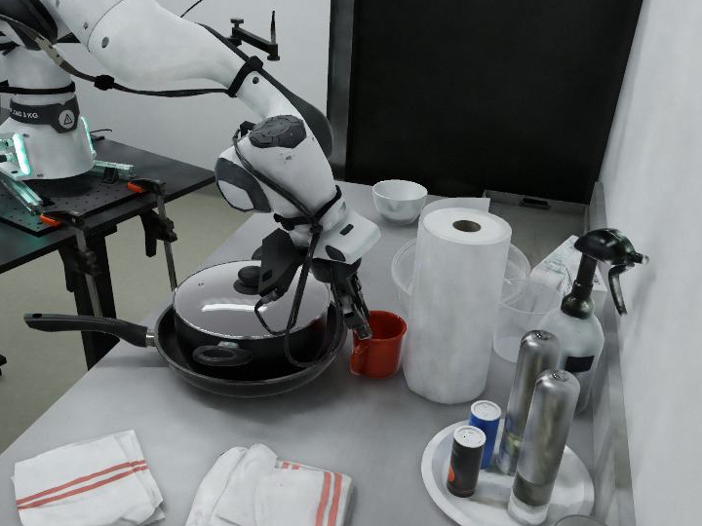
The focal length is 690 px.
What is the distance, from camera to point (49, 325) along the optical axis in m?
1.07

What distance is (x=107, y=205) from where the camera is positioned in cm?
137.7

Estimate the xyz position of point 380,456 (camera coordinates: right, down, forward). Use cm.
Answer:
(4.2, 27.2, 95.4)

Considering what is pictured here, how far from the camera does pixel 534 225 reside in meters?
1.68

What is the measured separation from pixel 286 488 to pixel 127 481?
0.20m

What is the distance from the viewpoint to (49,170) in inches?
53.88

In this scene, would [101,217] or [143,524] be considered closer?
[143,524]

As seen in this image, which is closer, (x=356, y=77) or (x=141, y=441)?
(x=141, y=441)

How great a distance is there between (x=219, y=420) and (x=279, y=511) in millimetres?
221

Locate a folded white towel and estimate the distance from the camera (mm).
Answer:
(260,489), 856 mm

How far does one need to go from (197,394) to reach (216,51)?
19.77 inches

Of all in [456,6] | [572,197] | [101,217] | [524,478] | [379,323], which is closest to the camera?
[524,478]

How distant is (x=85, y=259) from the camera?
1288 millimetres

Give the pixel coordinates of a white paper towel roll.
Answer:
(453, 374)

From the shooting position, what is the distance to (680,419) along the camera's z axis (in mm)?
648

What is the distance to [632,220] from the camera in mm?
1151

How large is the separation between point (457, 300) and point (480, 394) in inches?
7.92

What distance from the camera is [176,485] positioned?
891 millimetres

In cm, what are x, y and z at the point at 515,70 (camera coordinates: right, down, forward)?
(40.5, -47.2, 171.3)
